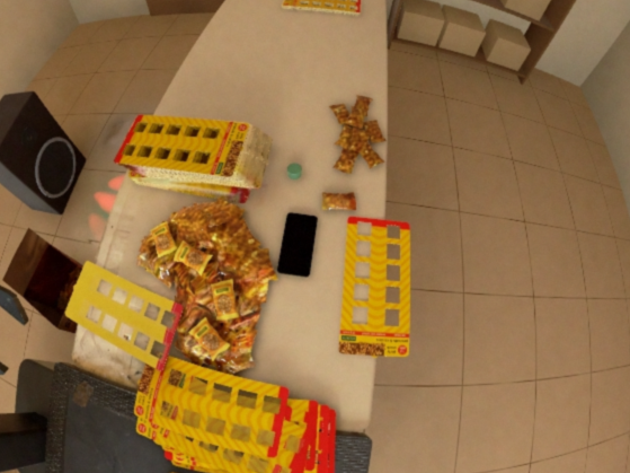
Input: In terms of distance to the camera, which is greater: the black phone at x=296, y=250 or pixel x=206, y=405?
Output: black phone at x=296, y=250
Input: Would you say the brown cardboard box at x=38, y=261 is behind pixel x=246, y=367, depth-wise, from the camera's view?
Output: Yes
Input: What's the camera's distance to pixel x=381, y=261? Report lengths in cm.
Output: 78.4
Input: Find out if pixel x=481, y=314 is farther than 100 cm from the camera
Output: Yes
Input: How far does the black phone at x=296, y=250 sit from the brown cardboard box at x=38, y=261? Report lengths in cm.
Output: 137.3
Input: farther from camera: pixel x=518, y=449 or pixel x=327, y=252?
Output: pixel x=518, y=449
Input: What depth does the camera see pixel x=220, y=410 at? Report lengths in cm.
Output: 60.8
